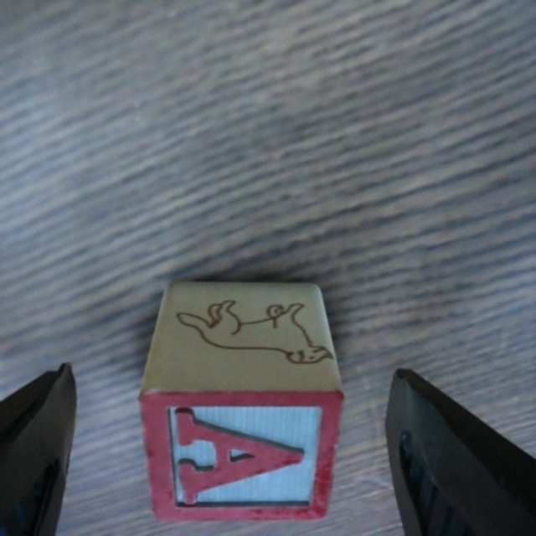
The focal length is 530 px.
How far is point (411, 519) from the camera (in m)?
0.087
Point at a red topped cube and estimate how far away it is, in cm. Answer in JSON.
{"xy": [210, 370], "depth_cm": 7.9}
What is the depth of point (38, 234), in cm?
9.6
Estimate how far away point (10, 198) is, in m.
0.092
